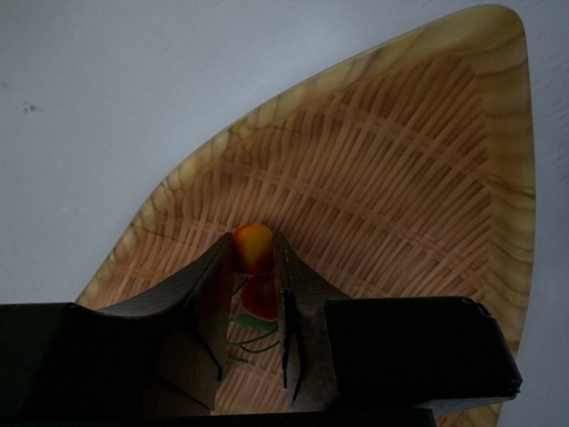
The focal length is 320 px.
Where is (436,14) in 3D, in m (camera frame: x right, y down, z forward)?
(0.074, -0.097, 0.157)

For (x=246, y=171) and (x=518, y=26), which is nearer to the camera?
(x=518, y=26)

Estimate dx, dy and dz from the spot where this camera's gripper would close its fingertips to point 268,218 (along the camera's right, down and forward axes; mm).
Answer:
(6, -4, 21)

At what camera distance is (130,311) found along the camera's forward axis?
6.6cm

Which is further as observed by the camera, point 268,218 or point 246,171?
point 268,218

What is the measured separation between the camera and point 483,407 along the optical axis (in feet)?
0.519

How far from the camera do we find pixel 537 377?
0.624 feet

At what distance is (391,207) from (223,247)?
8.0cm

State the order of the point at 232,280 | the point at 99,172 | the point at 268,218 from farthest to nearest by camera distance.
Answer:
the point at 99,172, the point at 268,218, the point at 232,280

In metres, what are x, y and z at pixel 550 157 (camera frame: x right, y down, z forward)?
(0.136, -0.029, 0.165)

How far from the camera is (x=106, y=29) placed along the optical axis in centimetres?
17.4

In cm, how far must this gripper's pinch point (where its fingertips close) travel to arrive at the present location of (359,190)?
5.3

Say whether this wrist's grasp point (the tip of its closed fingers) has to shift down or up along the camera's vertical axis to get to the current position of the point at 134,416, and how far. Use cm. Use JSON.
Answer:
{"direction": "down", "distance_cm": 2.8}

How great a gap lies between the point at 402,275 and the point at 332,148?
7.7 cm

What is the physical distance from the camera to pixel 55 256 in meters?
0.206

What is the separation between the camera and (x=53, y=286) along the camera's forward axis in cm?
21.1

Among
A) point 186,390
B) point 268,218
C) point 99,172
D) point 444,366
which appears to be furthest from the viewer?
point 99,172

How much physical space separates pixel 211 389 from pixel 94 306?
0.089 meters

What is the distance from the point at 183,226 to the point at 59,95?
110 mm

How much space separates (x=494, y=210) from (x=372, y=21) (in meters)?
0.108

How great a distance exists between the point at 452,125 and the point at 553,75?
9.4cm

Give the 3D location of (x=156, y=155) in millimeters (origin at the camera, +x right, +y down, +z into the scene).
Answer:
(-74, -34, 186)

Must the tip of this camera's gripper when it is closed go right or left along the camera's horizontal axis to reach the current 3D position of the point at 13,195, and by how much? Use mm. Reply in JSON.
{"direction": "left", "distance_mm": 154}

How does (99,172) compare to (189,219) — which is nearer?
(189,219)

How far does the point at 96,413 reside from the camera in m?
0.043

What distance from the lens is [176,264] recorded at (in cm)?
17.1

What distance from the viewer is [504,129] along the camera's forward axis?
103 mm
